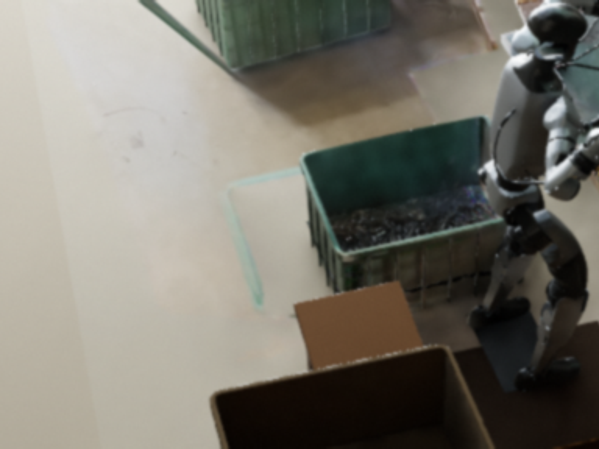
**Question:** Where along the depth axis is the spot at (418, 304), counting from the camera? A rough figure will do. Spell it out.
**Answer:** four hundred sixty-one centimetres

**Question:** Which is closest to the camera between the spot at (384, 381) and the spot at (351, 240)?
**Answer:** the spot at (384, 381)

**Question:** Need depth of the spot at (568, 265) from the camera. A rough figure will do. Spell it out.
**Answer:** four hundred three centimetres

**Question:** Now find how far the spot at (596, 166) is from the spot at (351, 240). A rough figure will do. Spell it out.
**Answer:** one hundred thirty-seven centimetres

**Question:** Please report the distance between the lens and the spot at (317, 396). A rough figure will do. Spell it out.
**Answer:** three hundred sixty-nine centimetres

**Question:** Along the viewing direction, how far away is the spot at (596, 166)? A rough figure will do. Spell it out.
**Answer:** three hundred fifty centimetres

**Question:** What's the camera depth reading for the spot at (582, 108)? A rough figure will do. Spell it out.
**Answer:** four hundred one centimetres

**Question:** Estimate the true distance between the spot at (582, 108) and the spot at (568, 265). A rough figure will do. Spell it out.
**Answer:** forty-two centimetres

